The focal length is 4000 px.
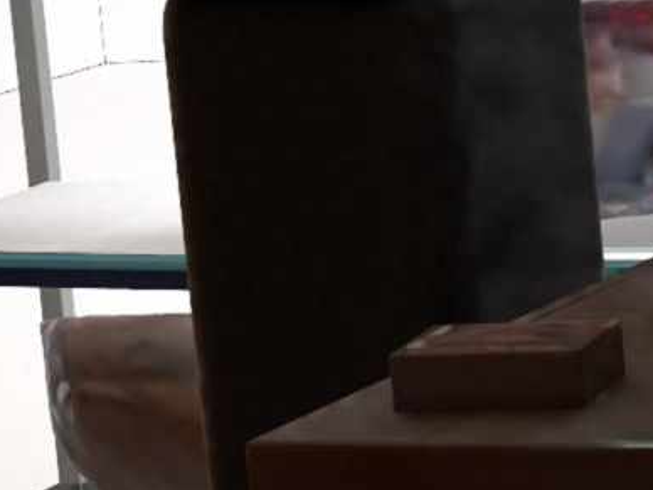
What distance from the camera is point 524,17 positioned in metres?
1.750

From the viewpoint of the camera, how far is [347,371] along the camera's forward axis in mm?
1714

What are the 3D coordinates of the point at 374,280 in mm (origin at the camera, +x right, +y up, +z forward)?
(20, -15, 1699)

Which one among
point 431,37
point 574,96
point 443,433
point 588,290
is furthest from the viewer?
point 574,96

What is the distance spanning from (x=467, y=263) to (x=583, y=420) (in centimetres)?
60.9

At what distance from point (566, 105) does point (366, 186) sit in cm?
13.6

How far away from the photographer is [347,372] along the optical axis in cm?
171.4

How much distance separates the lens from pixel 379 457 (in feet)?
3.573

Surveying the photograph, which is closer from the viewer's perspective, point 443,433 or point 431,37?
point 443,433

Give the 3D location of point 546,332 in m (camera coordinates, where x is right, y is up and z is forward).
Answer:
(0.062, -0.025, 1.134)

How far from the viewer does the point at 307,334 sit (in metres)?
1.720

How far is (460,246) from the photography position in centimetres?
169.8

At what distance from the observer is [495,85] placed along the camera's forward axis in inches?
67.88

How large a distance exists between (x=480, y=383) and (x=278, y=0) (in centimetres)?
60.6

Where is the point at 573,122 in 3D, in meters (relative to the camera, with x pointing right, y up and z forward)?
(0.111, 0.055, 1.793)

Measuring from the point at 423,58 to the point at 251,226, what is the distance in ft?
0.361

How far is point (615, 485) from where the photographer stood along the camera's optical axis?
105.8 centimetres

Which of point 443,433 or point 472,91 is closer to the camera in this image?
point 443,433

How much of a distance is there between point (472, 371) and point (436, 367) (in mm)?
10

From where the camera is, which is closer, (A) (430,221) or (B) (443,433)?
(B) (443,433)

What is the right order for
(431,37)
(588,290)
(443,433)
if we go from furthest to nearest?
(431,37)
(588,290)
(443,433)

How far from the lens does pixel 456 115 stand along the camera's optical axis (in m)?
1.693

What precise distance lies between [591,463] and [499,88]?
0.678 metres
